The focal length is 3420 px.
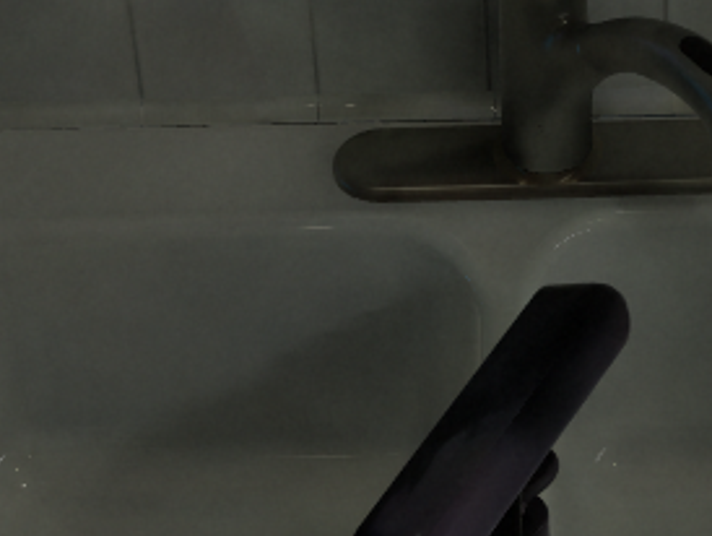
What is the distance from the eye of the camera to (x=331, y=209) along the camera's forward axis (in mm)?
2081

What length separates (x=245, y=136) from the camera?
213.5cm

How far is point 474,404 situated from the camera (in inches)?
49.72

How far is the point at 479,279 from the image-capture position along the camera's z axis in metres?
2.058

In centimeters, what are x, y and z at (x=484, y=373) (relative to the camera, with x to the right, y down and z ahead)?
(4.8, 3.9, 128.0)

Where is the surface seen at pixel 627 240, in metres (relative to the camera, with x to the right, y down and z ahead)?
(0.165, -0.017, 2.074)

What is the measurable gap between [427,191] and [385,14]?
0.373ft

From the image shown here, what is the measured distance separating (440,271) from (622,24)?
238 mm

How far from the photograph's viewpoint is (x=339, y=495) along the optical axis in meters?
2.181

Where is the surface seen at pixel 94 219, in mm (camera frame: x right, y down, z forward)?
(-160, -29, 2088)

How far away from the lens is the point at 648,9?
2088 millimetres

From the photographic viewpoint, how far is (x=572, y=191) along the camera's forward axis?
2.073 metres

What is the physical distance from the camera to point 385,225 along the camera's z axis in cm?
207.6

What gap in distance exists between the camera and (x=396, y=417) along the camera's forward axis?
7.133 feet

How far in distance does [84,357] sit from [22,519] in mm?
116

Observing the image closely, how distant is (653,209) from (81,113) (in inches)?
14.58
